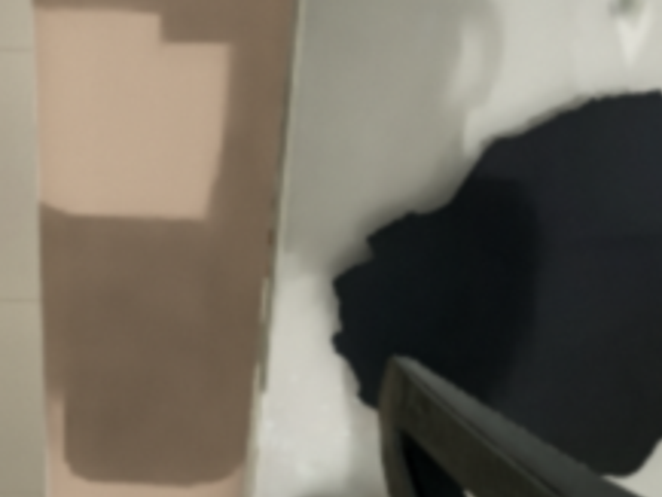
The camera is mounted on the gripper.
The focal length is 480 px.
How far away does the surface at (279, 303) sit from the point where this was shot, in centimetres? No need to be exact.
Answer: 32
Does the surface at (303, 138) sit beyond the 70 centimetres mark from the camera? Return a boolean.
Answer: False
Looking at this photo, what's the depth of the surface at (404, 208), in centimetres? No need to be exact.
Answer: 32
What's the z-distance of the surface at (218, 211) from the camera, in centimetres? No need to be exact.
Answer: 10
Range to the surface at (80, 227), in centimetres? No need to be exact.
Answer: 9
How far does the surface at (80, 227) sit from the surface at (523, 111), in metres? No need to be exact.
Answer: 0.28
